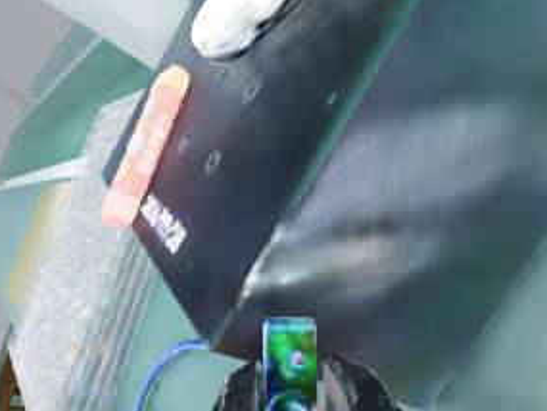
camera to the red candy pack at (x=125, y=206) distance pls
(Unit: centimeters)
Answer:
Approx. 17.0 cm.
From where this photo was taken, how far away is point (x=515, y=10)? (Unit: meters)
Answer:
Approx. 0.114 m.
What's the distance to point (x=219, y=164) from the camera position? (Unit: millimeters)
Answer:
Approx. 136 mm.
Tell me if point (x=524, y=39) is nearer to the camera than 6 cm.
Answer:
No.
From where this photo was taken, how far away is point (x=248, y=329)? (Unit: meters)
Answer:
Approx. 0.100 m.
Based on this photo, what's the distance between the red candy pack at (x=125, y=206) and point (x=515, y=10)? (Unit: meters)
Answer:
Approx. 0.150 m.
